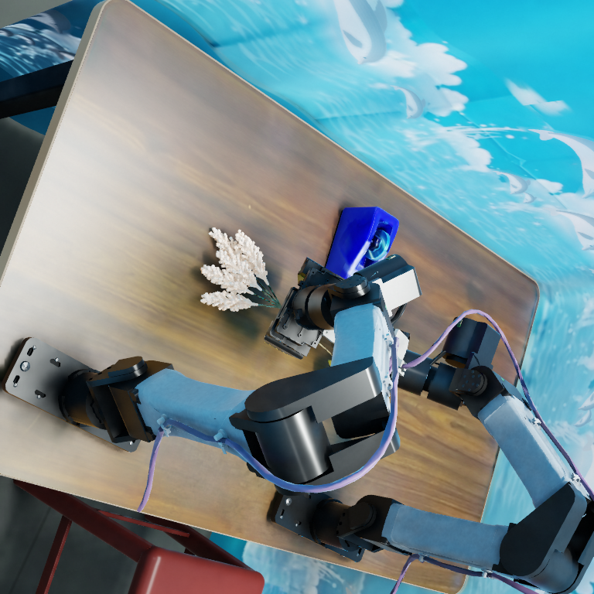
Quick one: depth of the tape roll seen at x=377, y=241?
A. 141 centimetres
B. 242 centimetres
Answer: A
What is the Euclidean distance between the tape roll seen at x=377, y=241 and the spot at pixel x=390, y=554?
A. 84 centimetres
B. 52 centimetres
Answer: B
What distance is the spot at pixel x=240, y=408 from the camera at?
A. 46 centimetres
B. 91 centimetres
Answer: B
how far apart the spot at pixel x=241, y=250 and the spot at pixel x=382, y=438
A. 49 centimetres
B. 9 centimetres
C. 16 centimetres
D. 28 centimetres
Answer: A
Tell me if the spot at pixel x=86, y=563 is nearer to the camera than 110 centimetres.
A. Yes
B. No
Answer: B
distance from the spot at pixel x=148, y=405 to the spot at pixel x=240, y=408?
A. 8 centimetres
B. 24 centimetres
C. 16 centimetres
D. 11 centimetres
Answer: C
